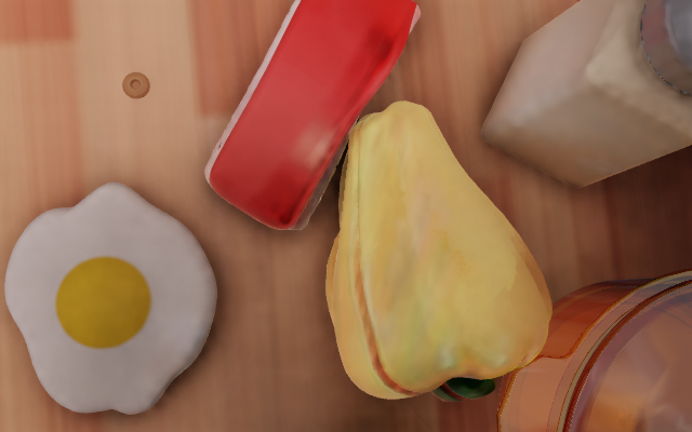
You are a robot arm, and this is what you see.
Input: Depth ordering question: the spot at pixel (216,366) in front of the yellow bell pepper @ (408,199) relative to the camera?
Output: No
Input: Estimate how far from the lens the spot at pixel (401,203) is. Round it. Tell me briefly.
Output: Its depth is about 15cm.
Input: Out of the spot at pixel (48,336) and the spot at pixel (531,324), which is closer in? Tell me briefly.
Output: The spot at pixel (531,324) is closer to the camera.
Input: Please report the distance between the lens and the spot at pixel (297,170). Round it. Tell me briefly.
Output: Estimated at 16cm.
